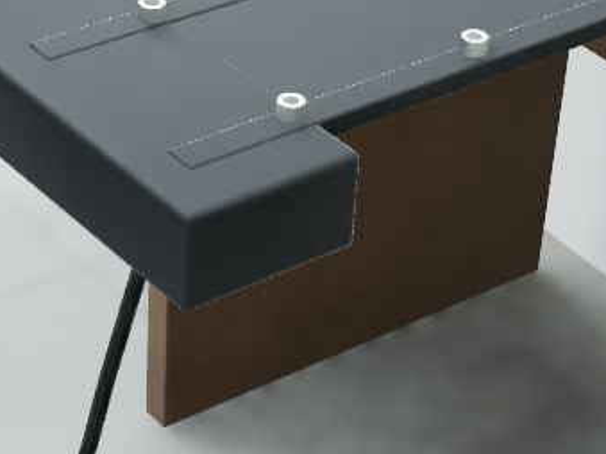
**Question:** Of the two, point <102, 417> and point <176, 374>, which one is farther back?
**Answer:** Of point <102, 417> and point <176, 374>, the more distant from the viewpoint is point <176, 374>.

**Question:** What is the distance between the camera and point <451, 390>? Report lengths in m.
**Answer:** The distance between the lens and point <451, 390> is 1.71 m.

**Question:** How far is point <392, 338> from me, looking through this camera? Report lengths in m.
**Answer:** The camera sees point <392, 338> at a depth of 1.77 m.

**Question:** Let me know the depth of point <513, 231>. Report lengths in m.
**Answer:** The distance from the camera to point <513, 231> comes out to 1.81 m.

**Question:** Give me the depth of point <152, 417>. Report lengths in m.
**Answer:** The range from the camera to point <152, 417> is 1.66 m.

**Question:** Tell me how far into the scene point <267, 95> sits, measured from the camera. Report lengths in m.
**Answer:** Relative to the camera, point <267, 95> sits at a depth of 0.64 m.

